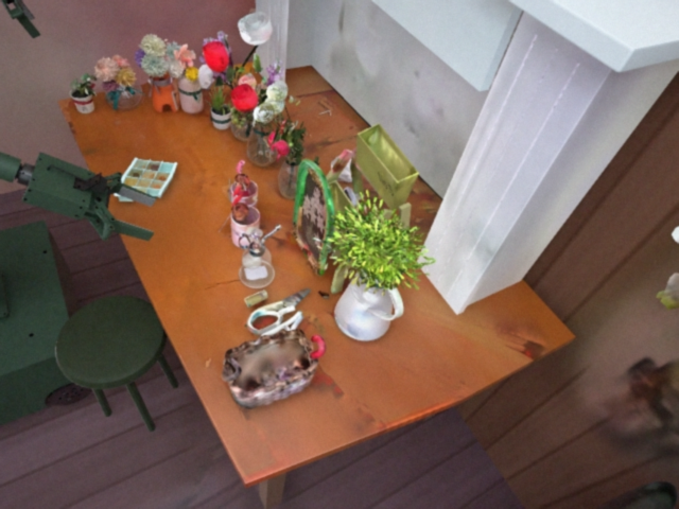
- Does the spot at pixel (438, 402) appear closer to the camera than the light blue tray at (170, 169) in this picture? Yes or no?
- yes
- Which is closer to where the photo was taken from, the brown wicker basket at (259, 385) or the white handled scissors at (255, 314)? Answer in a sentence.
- The brown wicker basket sits closer.
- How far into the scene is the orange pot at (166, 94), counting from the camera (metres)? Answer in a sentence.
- I'd say 1.314 meters.
